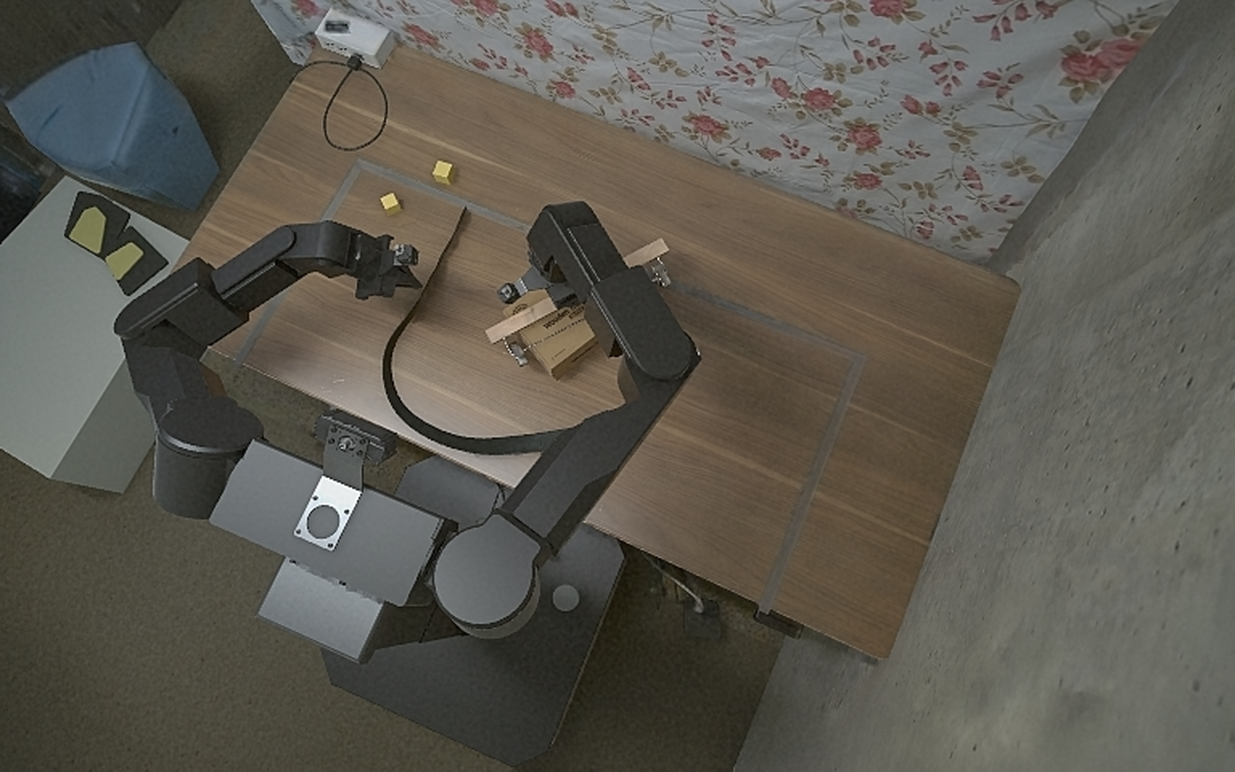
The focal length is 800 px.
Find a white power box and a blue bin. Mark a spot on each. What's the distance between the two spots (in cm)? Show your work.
White power box: at (340, 36), depth ≈ 159.8 cm
Blue bin: at (123, 126), depth ≈ 209.8 cm
Offset across the image ≈ 74.5 cm
Depth offset = 209.8 − 159.8 = 50.0 cm
Total distance = √(offset across the image² + depth offset²) = √(74.5² + 50.0²) = 89.7 cm
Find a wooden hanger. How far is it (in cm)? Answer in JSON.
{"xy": [492, 333], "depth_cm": 139.5}
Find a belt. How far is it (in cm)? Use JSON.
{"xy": [393, 396], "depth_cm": 143.6}
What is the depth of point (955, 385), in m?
1.424
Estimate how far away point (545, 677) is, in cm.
190.7
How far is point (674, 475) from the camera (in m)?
1.398
